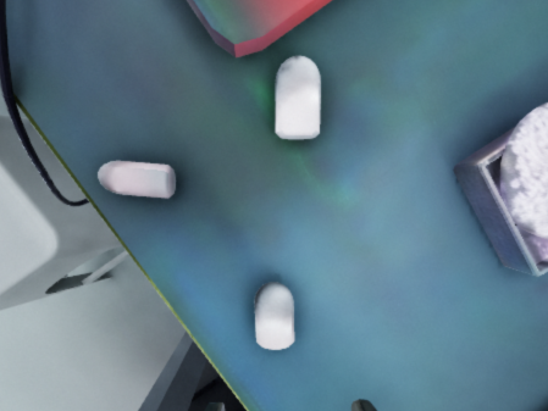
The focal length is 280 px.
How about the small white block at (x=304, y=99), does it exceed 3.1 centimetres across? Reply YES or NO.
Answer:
NO.
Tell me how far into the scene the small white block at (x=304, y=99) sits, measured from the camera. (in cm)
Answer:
12.2
